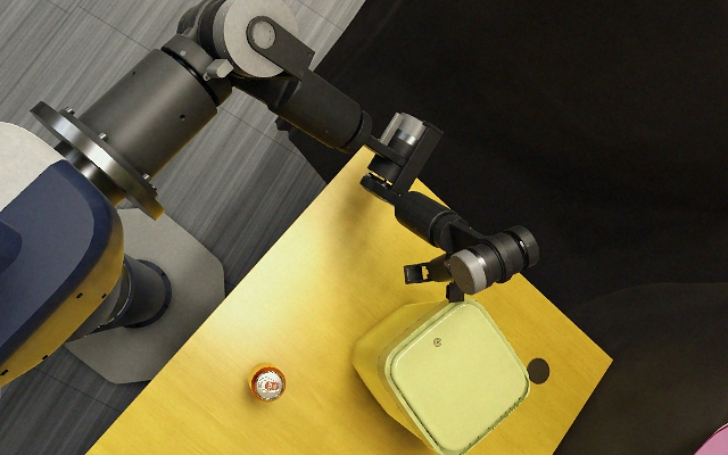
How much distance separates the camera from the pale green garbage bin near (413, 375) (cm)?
93.7 cm
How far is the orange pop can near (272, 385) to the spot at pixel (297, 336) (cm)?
15.1 cm
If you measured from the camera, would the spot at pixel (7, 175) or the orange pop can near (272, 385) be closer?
the spot at pixel (7, 175)
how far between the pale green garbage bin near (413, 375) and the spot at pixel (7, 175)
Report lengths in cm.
64.5 cm
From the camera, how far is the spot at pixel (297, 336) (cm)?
119.0 cm
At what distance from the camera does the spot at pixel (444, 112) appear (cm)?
150.7 cm
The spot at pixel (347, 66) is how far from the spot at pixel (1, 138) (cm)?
123.0 cm
